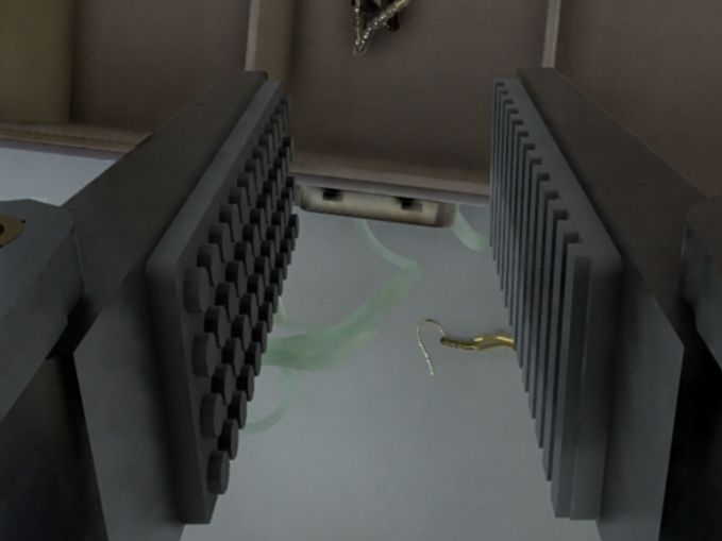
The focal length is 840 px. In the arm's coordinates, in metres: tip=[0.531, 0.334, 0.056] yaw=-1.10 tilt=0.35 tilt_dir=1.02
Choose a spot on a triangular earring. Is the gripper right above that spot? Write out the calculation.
Triangular earring: pixel (381, 1)
Where the gripper would land: (488, 151)
Gap right in the picture ~ -0.028 m
Gap up in the picture ~ 0.041 m
Picture right, in the arm's axes = (cos(yaw), sin(yaw)) = (cos(-1.10), sin(-1.10)) = (0.454, -0.891)
Picture up, in the arm's axes = (-sin(yaw), cos(yaw)) = (0.891, 0.454)
Move = gap right * picture right + gap up * picture up = -0.028 * (0.454, -0.891) + 0.041 * (0.891, 0.454) = (0.024, 0.044) m
Goal = tip + move = (0.531, 0.334) + (0.024, 0.044) = (0.555, 0.378) m
Length of the move = sqrt(0.024**2 + 0.044**2) = 0.050 m
Lined up (within 0.02 m)? 0.050 >= 0.02, so no
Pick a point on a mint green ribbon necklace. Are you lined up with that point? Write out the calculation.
Mint green ribbon necklace: pixel (338, 342)
Where the gripper would land: (488, 151)
Gap right in the picture ~ -0.045 m
Gap up in the picture ~ -0.057 m
Picture right, in the arm's axes = (cos(yaw), sin(yaw)) = (cos(-1.10), sin(-1.10)) = (0.454, -0.891)
Picture up, in the arm's axes = (-sin(yaw), cos(yaw)) = (0.891, 0.454)
Move = gap right * picture right + gap up * picture up = -0.045 * (0.454, -0.891) + (-0.057) * (0.891, 0.454) = (-0.071, 0.014) m
Goal = tip + move = (0.531, 0.334) + (-0.071, 0.014) = (0.460, 0.348) m
Length of the move = sqrt((-0.071)**2 + 0.014**2) = 0.072 m
Lined up (within 0.02 m)? 0.072 >= 0.02, so no
